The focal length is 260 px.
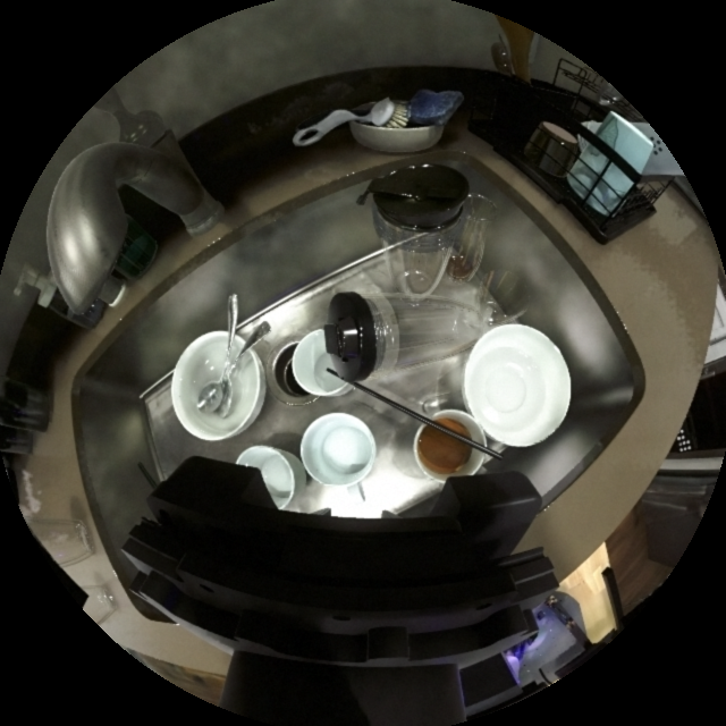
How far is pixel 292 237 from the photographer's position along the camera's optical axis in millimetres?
320

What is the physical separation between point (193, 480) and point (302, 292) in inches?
16.17

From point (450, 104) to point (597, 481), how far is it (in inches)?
16.79

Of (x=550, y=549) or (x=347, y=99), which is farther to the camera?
(x=347, y=99)

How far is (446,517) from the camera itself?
0.04m

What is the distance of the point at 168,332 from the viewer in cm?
33.4

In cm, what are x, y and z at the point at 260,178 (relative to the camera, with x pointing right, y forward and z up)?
(-14.0, 26.9, 25.2)

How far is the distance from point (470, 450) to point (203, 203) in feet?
1.49

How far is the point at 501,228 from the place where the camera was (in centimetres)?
29.9

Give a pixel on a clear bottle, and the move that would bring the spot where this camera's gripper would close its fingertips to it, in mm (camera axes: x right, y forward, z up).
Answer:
[418, 317], offset (61, 120, 141)

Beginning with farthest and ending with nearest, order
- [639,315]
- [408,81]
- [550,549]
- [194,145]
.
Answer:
[408,81]
[194,145]
[639,315]
[550,549]

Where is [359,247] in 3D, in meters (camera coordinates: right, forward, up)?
(-0.007, 0.403, 0.193)

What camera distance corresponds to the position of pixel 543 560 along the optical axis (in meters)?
0.03

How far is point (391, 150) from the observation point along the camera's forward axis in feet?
0.81

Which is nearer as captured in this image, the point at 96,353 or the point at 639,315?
the point at 639,315

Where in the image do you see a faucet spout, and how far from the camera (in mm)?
(104, 233), 56 mm

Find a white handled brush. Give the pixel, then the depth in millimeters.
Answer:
(386,110), 213 millimeters

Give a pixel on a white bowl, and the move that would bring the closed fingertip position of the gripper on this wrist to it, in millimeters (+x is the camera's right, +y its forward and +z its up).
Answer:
[509, 402], offset (214, 184, 37)

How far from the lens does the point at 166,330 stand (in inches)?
12.88

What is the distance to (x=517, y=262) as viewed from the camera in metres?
0.31

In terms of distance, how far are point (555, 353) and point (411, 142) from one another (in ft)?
1.12
